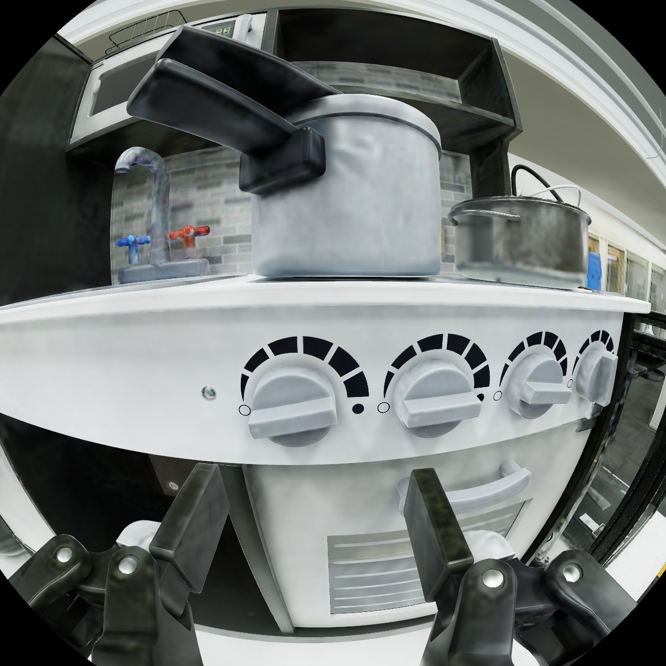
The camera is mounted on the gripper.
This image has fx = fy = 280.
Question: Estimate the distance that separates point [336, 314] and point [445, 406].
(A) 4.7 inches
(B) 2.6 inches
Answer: B

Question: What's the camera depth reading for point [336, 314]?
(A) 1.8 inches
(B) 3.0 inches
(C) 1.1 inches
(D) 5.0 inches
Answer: D

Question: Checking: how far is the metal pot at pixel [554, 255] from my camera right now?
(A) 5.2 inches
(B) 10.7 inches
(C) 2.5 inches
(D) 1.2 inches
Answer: A

